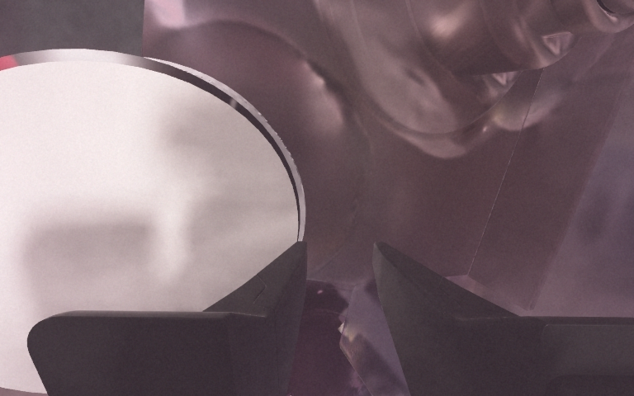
Q1. How big is the sideways gap from the hand to the dark-rimmed lid seen at 182,74, and which way?
A1. 5.9 cm left

Q2. How big is the sideways gap from the hand to the spot at pixel 626,10, and which way?
A2. 15.6 cm right

Q3. How big is the sideways gap from the hand to the spot at pixel 231,102, and which way?
A3. 4.5 cm left

